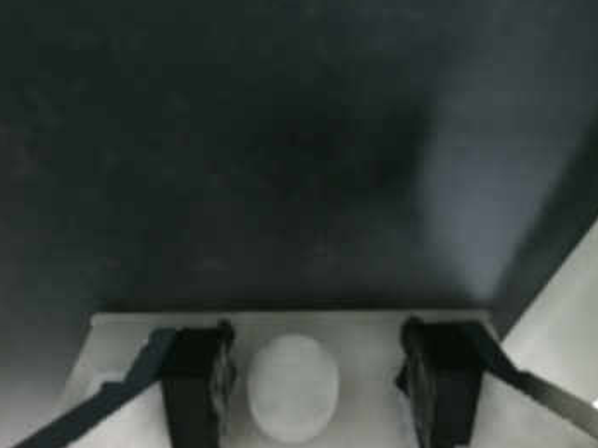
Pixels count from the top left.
[request] Need depth of the surface at 38,316 from the camera. [centimetres] Write numbers in words.
[reply] Eleven centimetres.
[request] Need depth of the surface at 543,226 from the camera. [centimetres] Write numbers in words.
[reply] Eight centimetres.
[request] Need depth of the surface at 500,147 from the camera. [centimetres] Write numbers in words.
[reply] Seven centimetres.
[request] Need depth of the surface at 78,226 from the camera. [centimetres] Write numbers in words.
[reply] Eight centimetres.
[request] Need depth of the surface at 214,440 from the camera. [centimetres] Write numbers in words.
[reply] Seven centimetres.
